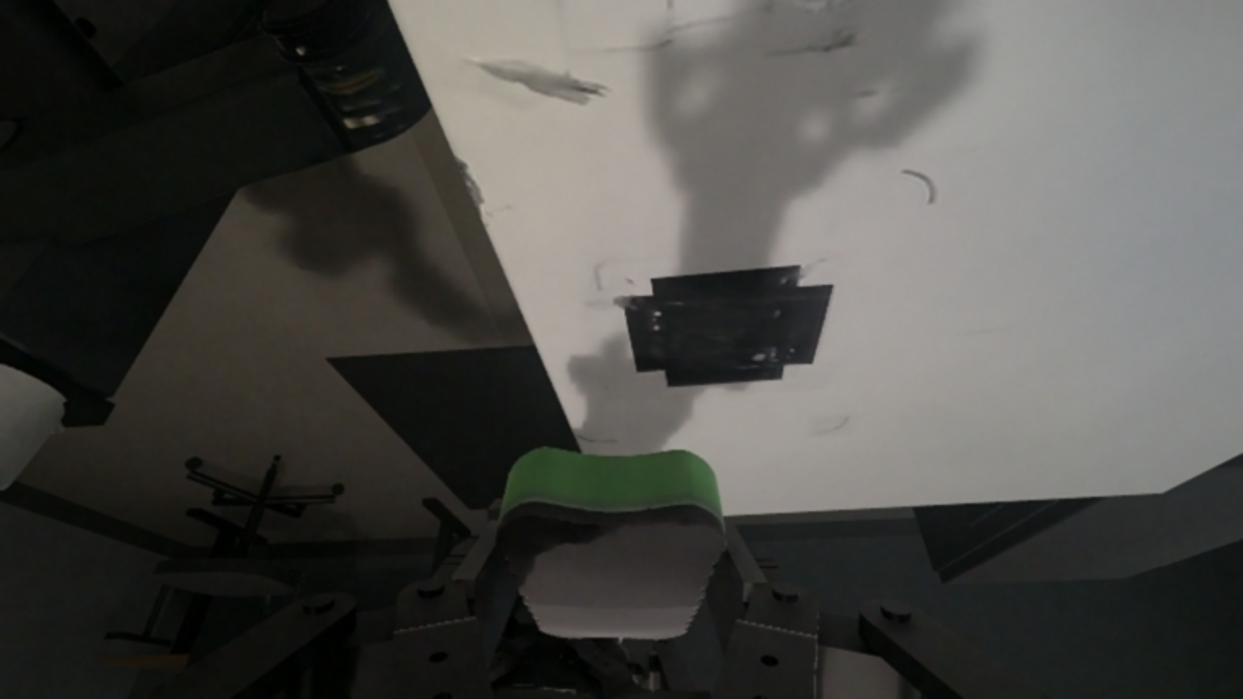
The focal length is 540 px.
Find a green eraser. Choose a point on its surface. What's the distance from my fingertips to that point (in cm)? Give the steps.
Where the fingertips would meet: at (611, 562), depth ≈ 14.4 cm
Green eraser: at (598, 520), depth ≈ 11.6 cm
Ahead = object depth − fingertip depth = 11.6 − 14.4 = -2.8 cm
Right of the fingertips ≈ -0.2 cm
Down from the fingertips ≈ -2.0 cm
Straight-line distance = √(ahead² + right² + down²) = √((-2.8)² + (-0.2)² + (-2.0)²) = 3.4 cm
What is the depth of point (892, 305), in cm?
41.4
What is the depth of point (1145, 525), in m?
1.10
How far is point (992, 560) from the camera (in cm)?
132.4
